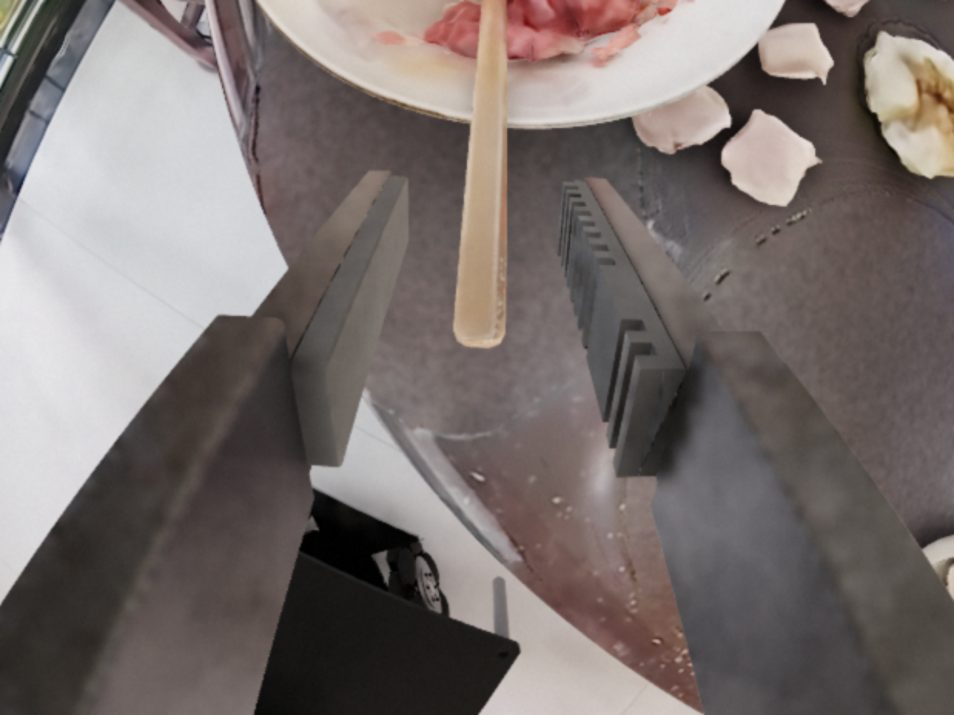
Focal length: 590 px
Relative to the fingertips, is the light wooden stick seen at (486, 207) or the spot at (608, 620) nearer? Answer: closer: the light wooden stick seen at (486, 207)
